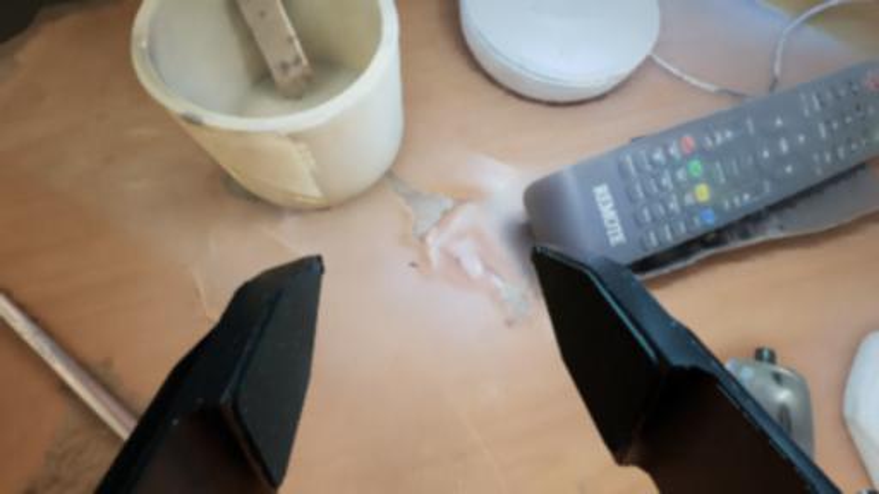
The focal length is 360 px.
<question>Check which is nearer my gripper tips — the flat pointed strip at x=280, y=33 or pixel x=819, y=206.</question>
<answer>flat pointed strip at x=280, y=33</answer>
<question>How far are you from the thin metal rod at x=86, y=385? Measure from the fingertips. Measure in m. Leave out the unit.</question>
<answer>0.166</answer>
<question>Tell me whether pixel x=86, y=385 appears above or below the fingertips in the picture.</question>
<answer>below</answer>
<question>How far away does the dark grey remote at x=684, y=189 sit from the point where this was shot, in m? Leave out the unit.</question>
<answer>0.158</answer>
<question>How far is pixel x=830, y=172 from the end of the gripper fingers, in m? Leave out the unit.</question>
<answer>0.218</answer>
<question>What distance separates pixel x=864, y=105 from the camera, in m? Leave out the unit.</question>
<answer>0.184</answer>
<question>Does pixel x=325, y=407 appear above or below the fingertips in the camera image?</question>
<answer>below</answer>
